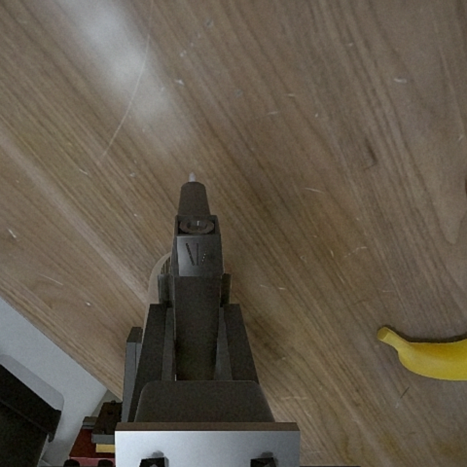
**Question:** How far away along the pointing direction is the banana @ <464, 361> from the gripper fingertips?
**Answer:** 12.4 centimeters.

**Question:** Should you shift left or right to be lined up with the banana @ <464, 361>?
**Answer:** That's right.

